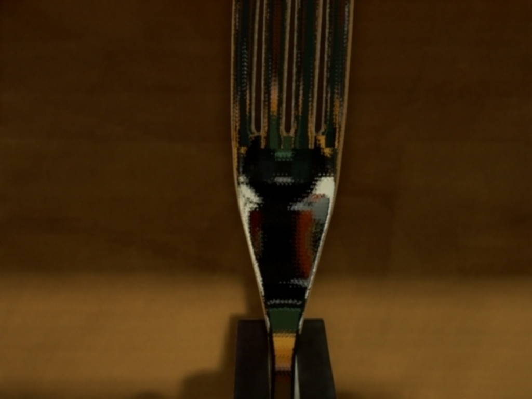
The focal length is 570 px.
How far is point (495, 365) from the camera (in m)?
0.177
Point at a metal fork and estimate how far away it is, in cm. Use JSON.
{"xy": [277, 161], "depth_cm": 11.3}
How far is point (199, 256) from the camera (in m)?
0.160
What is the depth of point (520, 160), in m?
0.146
